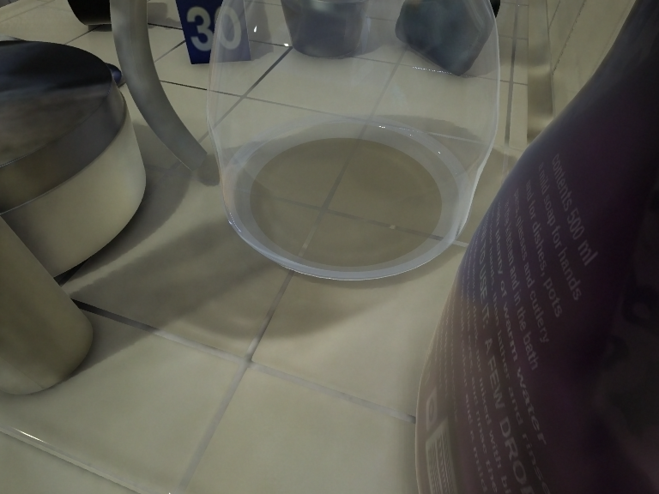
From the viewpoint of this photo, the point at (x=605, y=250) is 5.2 cm away.
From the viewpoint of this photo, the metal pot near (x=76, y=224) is 20.1 cm away.
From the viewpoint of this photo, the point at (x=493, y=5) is 32.5 cm away.
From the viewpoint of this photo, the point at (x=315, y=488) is 15.0 cm away.
